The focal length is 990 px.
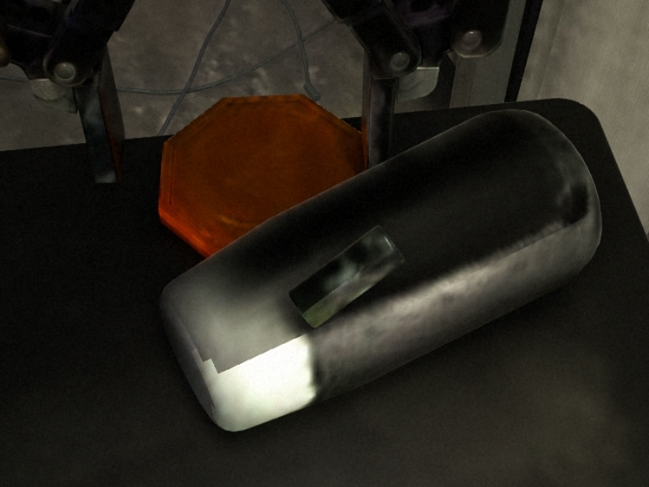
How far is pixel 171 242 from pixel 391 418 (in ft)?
0.282

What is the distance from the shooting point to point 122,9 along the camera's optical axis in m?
0.235

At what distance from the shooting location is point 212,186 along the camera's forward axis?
0.300 meters

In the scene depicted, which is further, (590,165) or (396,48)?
(590,165)

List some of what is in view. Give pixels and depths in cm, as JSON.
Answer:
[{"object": "black rounded cylinder", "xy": [373, 279], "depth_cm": 20.8}]

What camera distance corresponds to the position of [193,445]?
0.257 metres

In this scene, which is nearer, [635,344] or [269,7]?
[635,344]

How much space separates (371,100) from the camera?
270 mm

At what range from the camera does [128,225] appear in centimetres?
30.0

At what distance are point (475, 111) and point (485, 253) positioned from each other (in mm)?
99

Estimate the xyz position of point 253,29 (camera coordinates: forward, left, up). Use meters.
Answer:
(1.587, 0.114, 0.342)

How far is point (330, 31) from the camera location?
158.6 cm

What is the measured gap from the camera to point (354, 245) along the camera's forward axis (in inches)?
8.23

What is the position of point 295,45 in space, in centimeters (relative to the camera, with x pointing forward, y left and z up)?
(156.4, 4.7, 31.3)

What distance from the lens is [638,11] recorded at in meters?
0.646

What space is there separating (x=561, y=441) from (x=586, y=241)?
53 mm

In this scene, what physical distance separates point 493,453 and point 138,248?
0.119 metres

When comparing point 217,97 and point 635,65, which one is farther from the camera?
point 217,97
